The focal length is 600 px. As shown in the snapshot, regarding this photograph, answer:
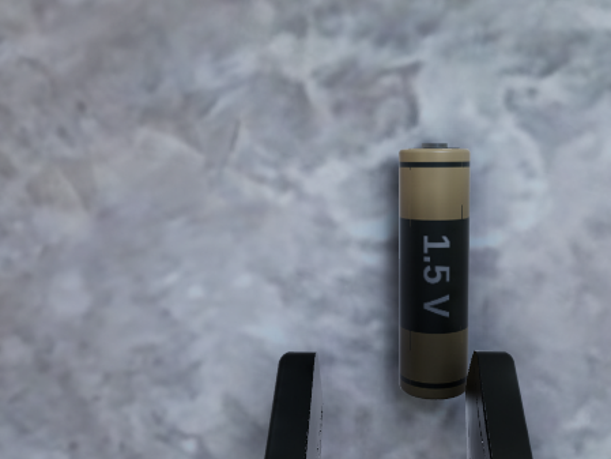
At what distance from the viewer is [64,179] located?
0.135m

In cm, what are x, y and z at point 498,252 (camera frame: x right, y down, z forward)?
(4.2, 0.5, 12.4)

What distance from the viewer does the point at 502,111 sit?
120 millimetres

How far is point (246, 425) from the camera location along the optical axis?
13.6 cm

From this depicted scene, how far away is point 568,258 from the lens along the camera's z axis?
0.400 feet

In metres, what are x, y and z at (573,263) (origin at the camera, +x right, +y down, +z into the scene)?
(0.058, 0.007, 0.122)

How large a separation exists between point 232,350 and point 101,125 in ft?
0.182

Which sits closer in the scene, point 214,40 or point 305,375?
point 305,375

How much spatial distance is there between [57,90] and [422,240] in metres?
0.083

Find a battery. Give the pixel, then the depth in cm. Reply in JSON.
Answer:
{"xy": [447, 199], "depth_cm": 11.0}

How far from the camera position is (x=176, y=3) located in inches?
4.99

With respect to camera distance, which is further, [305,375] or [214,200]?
[214,200]

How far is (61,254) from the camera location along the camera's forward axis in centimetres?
13.7

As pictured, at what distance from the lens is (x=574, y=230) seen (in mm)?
121

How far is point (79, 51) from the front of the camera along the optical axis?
0.429 ft

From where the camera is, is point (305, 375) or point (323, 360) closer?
point (305, 375)

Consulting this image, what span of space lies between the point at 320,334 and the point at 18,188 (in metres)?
0.072
